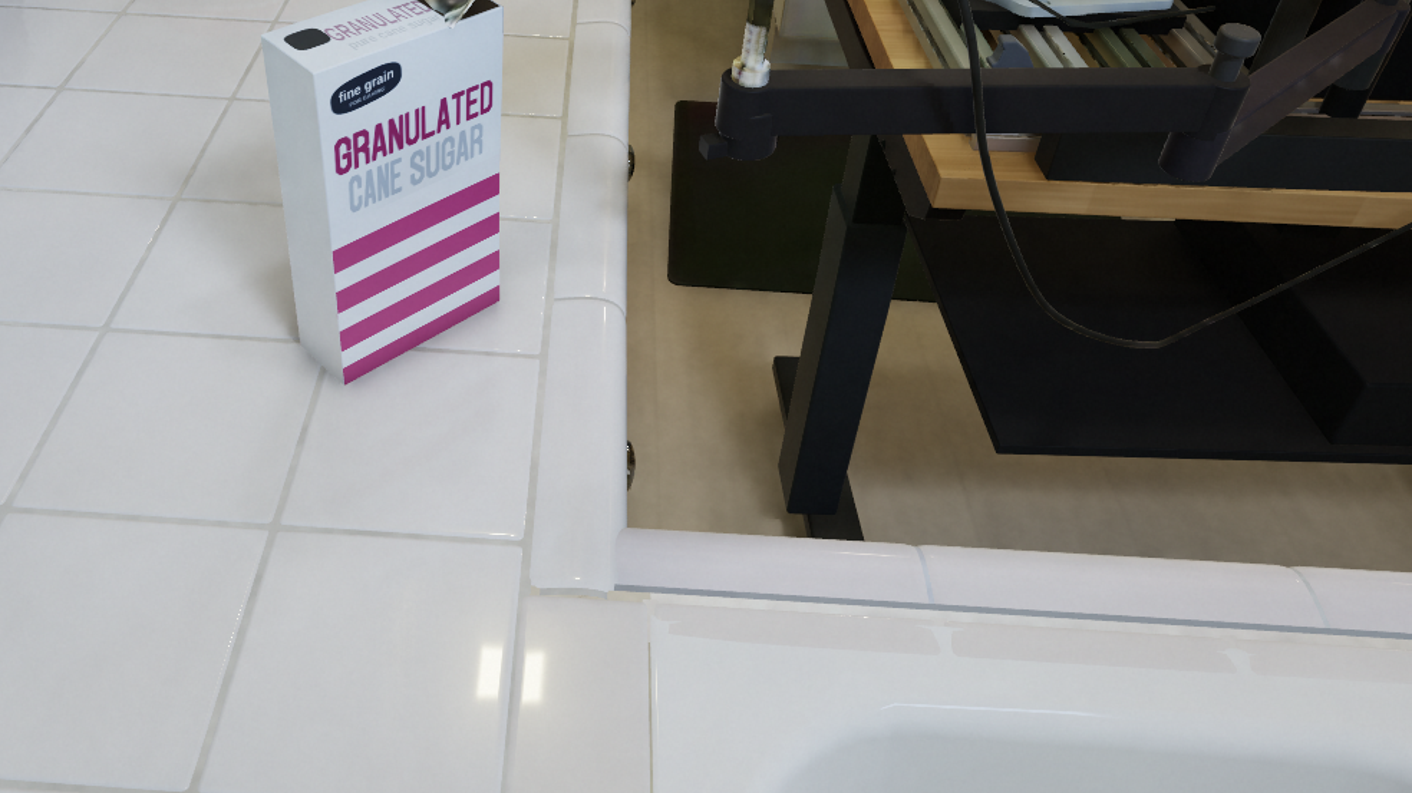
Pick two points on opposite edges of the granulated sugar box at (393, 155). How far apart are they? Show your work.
True size ≈ 10.1 cm
Edge pixels: (278, 170), (500, 142)
Size in the image = √((500 - 278)² + (170 - 142)²) = 224 px
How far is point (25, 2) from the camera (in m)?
0.842
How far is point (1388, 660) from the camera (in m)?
0.439
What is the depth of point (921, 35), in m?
1.095
